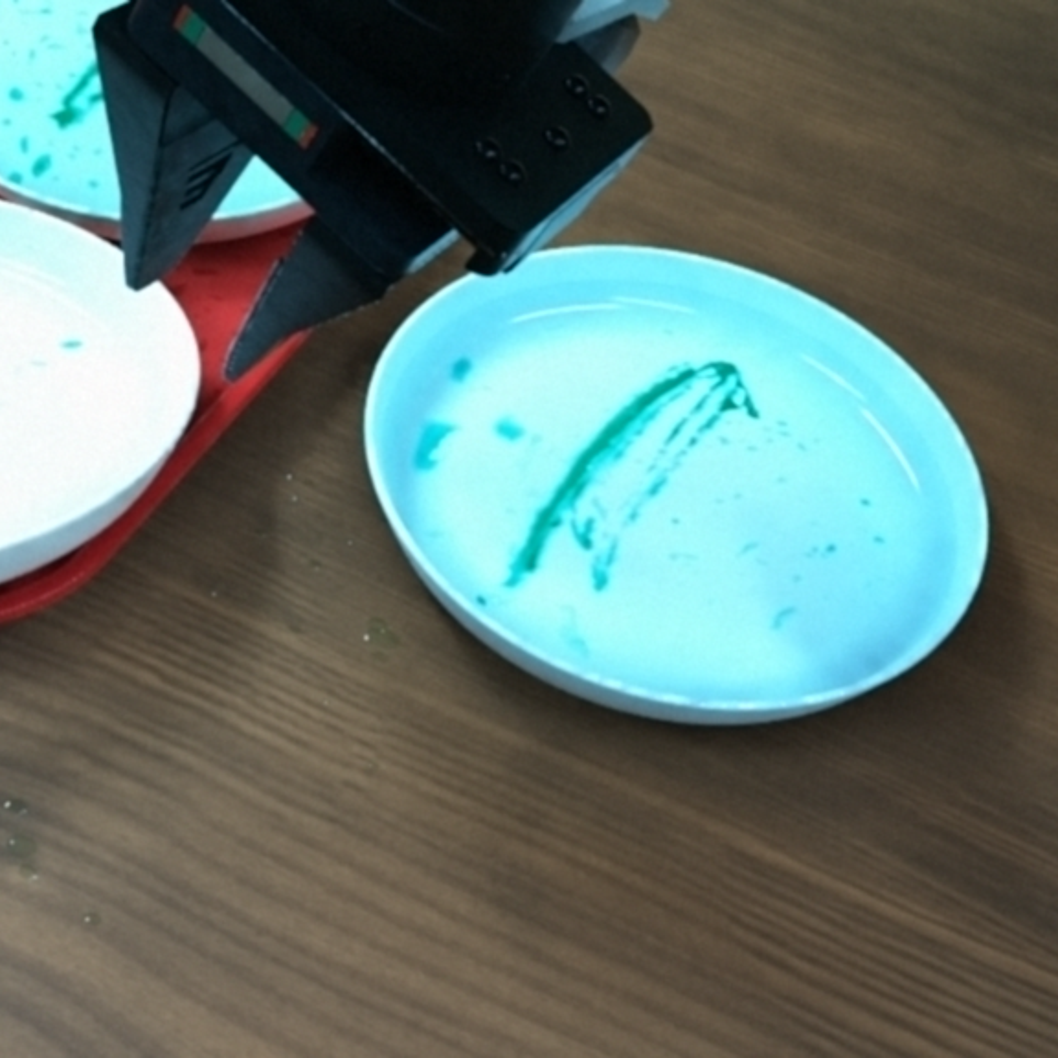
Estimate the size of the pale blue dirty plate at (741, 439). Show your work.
Physical size: about 18.5 cm
Opposite edges: (371, 386), (975, 587)
Apparent size = sqrt((975 - 371)^2 + (587 - 386)^2) = 637 px
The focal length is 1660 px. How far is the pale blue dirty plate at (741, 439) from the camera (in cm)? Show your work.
Distance from the camera = focal length * physical size / apparent size = 1660 * 18.5 / 637 = 48.2 cm
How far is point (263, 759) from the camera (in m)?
0.424
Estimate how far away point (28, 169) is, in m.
0.552
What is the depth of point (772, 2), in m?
0.718
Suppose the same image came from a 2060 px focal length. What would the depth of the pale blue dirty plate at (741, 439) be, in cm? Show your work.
Distance from the camera = focal length * physical size / apparent size = 2060 * 18.5 / 637 = 59.8 cm
